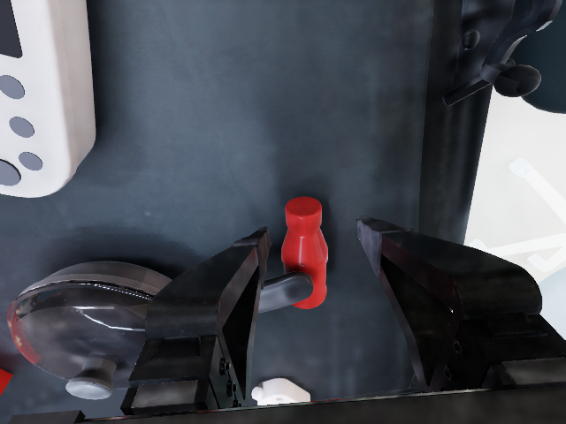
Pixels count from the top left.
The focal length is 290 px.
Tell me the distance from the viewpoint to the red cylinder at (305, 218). around 6in
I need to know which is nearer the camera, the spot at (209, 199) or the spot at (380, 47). the spot at (380, 47)
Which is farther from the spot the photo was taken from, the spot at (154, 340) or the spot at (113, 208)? the spot at (113, 208)
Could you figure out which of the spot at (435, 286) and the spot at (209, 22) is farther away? the spot at (209, 22)
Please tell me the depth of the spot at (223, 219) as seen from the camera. around 7in
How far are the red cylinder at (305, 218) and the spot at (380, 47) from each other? around 3in
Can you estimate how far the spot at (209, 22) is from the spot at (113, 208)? around 5in
